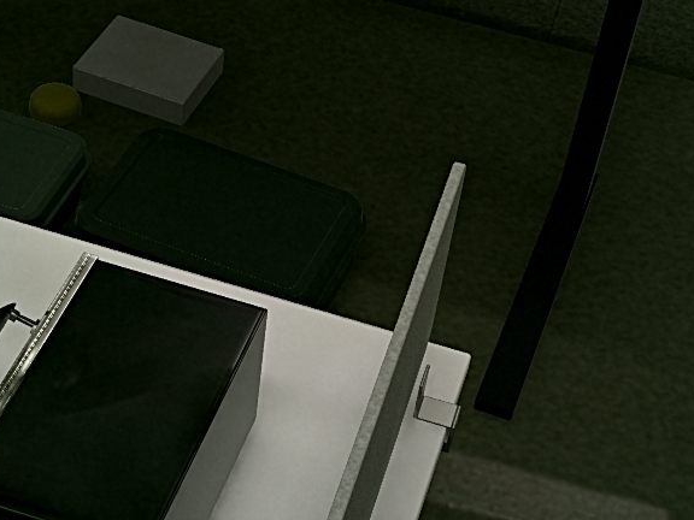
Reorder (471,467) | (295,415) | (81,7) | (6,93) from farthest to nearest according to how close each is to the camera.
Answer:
(81,7), (6,93), (471,467), (295,415)

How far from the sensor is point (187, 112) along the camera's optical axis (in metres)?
3.355

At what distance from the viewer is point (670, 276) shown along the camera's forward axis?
3.209m

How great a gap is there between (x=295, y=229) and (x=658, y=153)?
0.902 meters

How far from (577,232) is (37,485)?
1.715 m

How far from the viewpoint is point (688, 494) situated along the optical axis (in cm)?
282.8

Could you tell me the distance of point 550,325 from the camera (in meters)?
3.077

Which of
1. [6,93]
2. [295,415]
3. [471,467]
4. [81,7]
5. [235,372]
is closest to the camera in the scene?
[235,372]

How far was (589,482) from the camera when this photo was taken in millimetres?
2822

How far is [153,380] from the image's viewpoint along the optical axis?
182.5 centimetres

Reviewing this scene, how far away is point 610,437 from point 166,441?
1.302 meters

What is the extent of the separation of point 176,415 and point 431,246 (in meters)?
0.332

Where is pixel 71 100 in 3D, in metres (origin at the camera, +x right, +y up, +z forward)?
(-0.532, 0.309, 3.302)

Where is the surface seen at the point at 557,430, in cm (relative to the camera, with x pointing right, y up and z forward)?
(35.7, -28.9, 289.7)

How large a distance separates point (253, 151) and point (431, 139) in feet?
1.197

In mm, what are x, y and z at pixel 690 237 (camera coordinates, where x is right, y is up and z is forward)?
(664, 43, 3295)

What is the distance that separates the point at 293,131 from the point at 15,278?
4.138 ft

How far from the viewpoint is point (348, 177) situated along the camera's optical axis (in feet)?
10.847

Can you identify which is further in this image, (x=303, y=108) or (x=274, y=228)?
(x=303, y=108)

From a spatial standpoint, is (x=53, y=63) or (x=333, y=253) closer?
(x=333, y=253)

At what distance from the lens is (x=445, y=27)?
370.2cm

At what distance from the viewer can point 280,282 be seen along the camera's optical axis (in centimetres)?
285.8

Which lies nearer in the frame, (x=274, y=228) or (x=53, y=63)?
(x=274, y=228)
